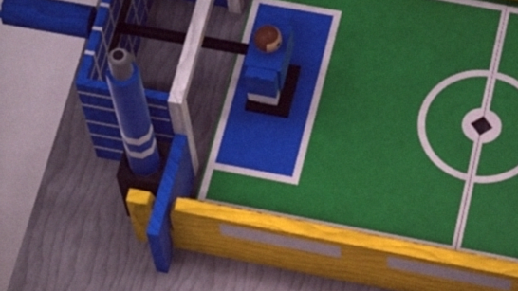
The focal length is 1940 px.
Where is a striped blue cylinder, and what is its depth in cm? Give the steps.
Pixel: (129, 74)
Edges: (116, 116), (147, 108)
Span in pixels = √((147 - 116)² + (116 - 108)²) = 32 px
Physical span ≈ 1.3 cm
Depth = focal length × physical span / span in pixels = 1940 × 1.3 / 32 = 78.8 cm
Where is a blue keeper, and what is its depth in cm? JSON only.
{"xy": [261, 69], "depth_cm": 82.8}
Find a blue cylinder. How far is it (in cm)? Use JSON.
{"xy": [68, 18], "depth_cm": 84.5}
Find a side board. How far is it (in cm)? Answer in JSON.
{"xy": [409, 256], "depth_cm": 79.7}
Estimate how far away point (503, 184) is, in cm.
84.2
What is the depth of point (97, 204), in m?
0.86
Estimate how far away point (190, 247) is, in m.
0.84
